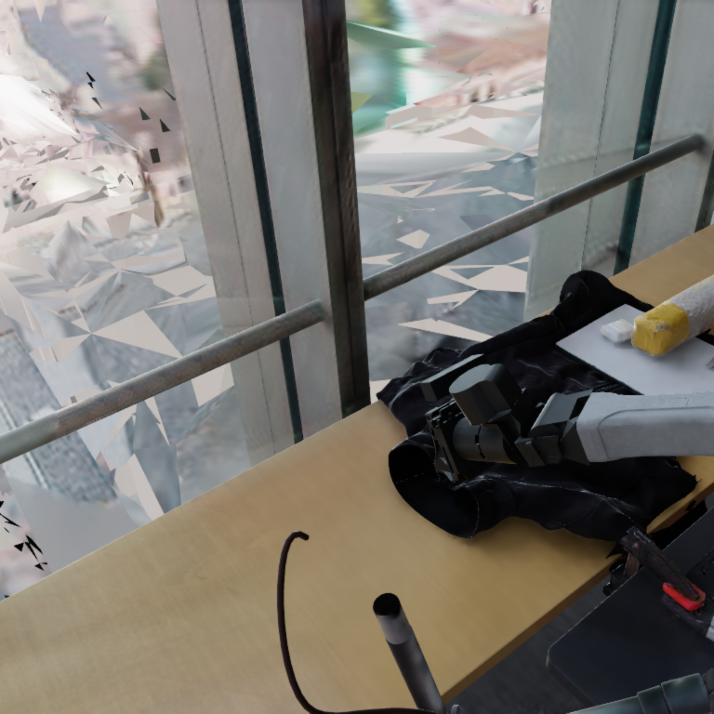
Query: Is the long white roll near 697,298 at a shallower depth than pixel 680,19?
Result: Yes
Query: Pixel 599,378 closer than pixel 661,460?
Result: No
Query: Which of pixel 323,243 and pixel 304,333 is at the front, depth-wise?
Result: Pixel 323,243
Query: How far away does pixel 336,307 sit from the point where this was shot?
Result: 1.17 metres
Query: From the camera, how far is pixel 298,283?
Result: 1.23 metres
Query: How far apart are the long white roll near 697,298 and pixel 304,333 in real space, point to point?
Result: 0.69 metres
